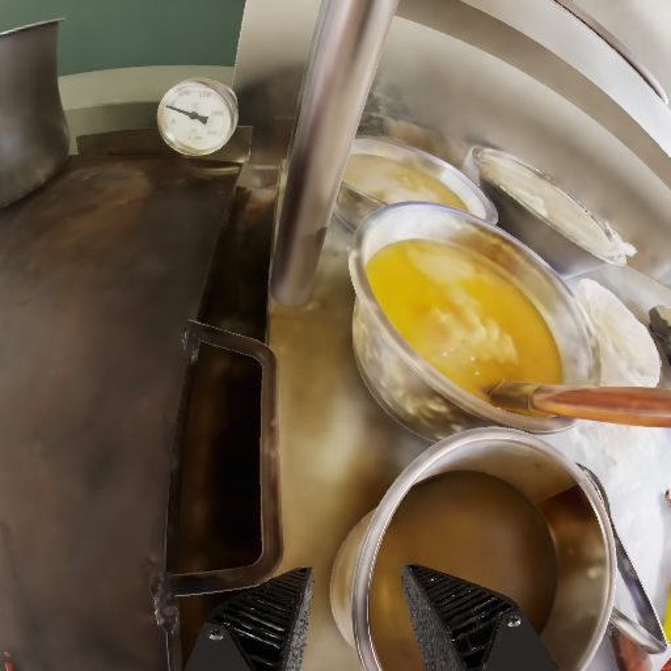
**Of the utensil at (x=606, y=400) and the temperature gauge at (x=201, y=119), which one is farther from the camera?**
the temperature gauge

**So is the spot at (x=460, y=565) further from the camera than 300 millimetres, would you say?**
nope

**Which of these is closer to the viewer: the spot at (x=164, y=146) or the spot at (x=212, y=641)?**
the spot at (x=212, y=641)

**Which lies at a shorter distance from the camera: the spot at (x=135, y=468) or the spot at (x=299, y=218)?**
the spot at (x=135, y=468)

**Compute the norm of the vector from the utensil at (x=606, y=400) to the temperature gauge at (x=201, y=119). Answer in millimetres.**
423 millimetres

**Quick one: depth of the spot at (x=63, y=477) (millimetres)?**
145 millimetres

**please estimate depth for the spot at (x=147, y=416)
Answer in millimetres.**
187 millimetres

